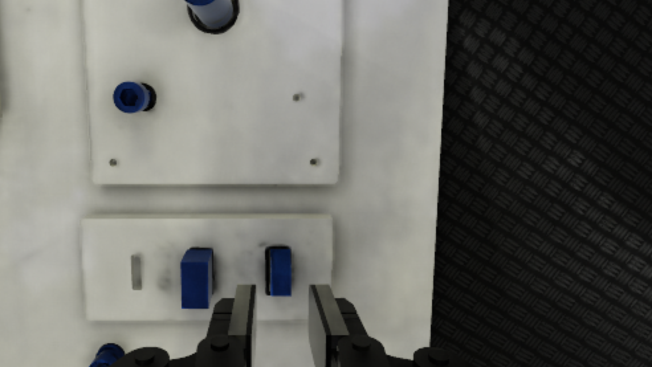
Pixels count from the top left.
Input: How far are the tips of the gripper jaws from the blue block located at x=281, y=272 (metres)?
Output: 0.038 m.
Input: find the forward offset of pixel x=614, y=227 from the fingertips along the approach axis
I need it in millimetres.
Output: 67 mm.
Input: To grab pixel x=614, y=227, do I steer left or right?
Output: Right.
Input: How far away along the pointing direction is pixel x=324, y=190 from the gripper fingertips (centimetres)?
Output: 6.1 cm.
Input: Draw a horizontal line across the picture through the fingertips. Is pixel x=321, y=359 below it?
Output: Yes.
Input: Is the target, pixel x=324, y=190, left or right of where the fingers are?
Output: Right.
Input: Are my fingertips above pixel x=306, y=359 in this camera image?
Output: Yes.
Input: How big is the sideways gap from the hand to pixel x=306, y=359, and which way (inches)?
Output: Right: 0.6 in.
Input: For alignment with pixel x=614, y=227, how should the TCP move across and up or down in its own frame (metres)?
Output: Right: 0.165 m; up: 0.012 m.
